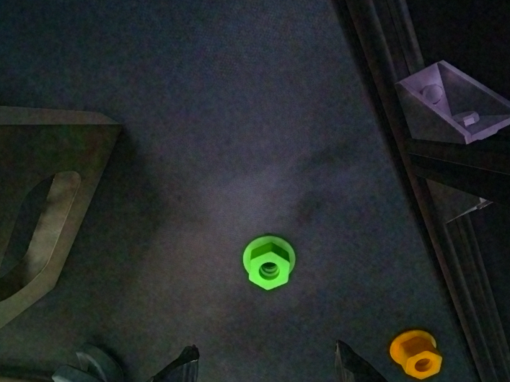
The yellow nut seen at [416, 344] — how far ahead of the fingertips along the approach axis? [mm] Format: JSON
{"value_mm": 50}

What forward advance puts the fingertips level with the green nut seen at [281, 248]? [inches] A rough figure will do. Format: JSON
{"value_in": 2}

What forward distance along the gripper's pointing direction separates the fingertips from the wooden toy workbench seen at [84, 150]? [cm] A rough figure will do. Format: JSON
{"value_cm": 4}

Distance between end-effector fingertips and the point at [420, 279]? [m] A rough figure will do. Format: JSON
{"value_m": 0.12}

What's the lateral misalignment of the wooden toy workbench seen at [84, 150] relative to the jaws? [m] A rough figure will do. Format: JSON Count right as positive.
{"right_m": -0.09}

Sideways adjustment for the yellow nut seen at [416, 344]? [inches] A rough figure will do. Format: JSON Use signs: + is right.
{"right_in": 4}

